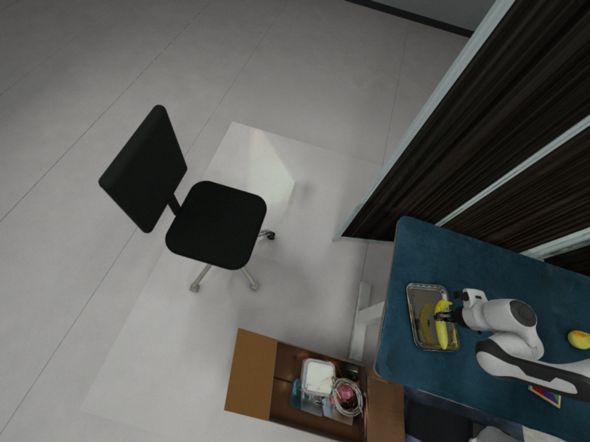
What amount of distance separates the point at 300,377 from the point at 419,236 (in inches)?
35.89

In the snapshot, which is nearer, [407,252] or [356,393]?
[407,252]

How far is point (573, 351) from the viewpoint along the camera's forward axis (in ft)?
3.622

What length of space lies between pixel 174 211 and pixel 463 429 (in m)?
1.559

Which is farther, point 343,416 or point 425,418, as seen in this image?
point 343,416

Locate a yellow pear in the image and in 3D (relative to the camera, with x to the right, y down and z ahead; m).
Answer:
(581, 338), at (1.157, 0.475, 1.068)

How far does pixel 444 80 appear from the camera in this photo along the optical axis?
2.674 ft

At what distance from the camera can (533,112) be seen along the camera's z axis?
3.054 ft

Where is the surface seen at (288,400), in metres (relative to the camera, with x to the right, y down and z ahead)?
(-0.030, 0.880, 1.295)

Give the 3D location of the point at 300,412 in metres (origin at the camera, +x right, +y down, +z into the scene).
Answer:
(0.028, 0.928, 1.280)

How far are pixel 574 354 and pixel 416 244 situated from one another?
0.755 metres

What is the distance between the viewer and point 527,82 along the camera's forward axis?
83.4cm

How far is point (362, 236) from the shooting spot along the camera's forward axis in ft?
6.427

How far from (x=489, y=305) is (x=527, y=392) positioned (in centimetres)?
55.7

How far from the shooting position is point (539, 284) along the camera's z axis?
4.011 feet

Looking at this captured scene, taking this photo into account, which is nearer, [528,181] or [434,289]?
[434,289]

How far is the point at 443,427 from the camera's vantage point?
3.467 feet

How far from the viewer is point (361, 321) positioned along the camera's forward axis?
1.661m

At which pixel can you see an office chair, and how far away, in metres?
[224, 230], 1.402 metres
